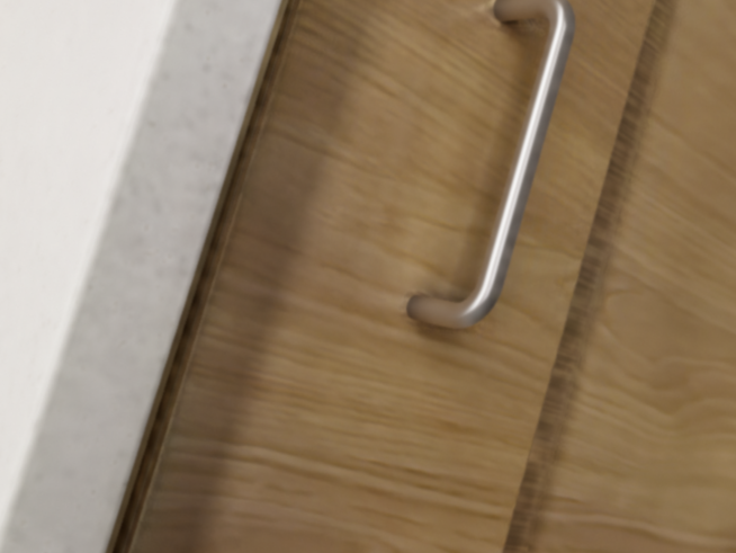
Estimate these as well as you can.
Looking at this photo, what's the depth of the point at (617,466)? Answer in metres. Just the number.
0.396
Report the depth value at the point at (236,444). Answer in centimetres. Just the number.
27.1
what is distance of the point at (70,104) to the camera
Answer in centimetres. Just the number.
26.4
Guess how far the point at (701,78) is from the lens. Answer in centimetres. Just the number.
39.9
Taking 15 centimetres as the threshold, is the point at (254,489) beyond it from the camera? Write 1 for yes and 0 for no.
1
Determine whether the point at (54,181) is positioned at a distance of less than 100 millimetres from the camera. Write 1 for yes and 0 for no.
0
